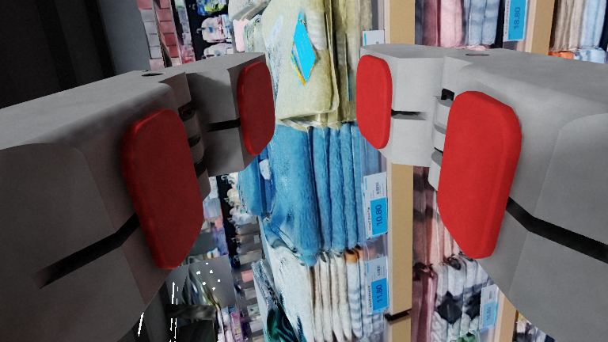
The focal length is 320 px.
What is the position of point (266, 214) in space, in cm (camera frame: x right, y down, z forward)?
(-7.9, 9.2, 66.7)

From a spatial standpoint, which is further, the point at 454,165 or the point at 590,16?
the point at 590,16

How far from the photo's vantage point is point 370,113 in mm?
115

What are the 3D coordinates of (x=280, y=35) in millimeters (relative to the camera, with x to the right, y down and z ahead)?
(-31, -182, 426)

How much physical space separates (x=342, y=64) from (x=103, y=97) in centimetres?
39.0

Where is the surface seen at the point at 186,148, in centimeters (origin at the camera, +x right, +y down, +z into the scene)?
(-2.6, -0.5, 7.0)

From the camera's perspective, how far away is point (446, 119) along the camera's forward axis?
0.278 feet

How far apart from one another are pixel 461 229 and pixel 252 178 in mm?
573

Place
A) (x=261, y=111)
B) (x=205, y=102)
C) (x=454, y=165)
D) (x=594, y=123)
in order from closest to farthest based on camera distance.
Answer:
1. (x=594, y=123)
2. (x=454, y=165)
3. (x=205, y=102)
4. (x=261, y=111)

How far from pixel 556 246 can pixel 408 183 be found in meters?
0.42

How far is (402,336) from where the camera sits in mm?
527

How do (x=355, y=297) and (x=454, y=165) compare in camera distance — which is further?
(x=355, y=297)

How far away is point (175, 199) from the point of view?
0.07m

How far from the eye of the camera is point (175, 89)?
0.264 feet

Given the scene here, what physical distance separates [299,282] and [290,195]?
0.422 ft

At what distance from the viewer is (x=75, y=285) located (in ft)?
0.16

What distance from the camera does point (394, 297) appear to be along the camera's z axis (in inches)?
19.61

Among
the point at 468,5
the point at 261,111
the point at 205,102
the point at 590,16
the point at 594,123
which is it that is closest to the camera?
the point at 594,123

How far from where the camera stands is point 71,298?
0.05 metres

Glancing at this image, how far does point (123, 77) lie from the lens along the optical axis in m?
0.08

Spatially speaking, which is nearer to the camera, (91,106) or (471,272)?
(91,106)

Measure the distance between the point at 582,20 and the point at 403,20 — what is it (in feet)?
1.36

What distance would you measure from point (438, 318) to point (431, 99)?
64.5 centimetres
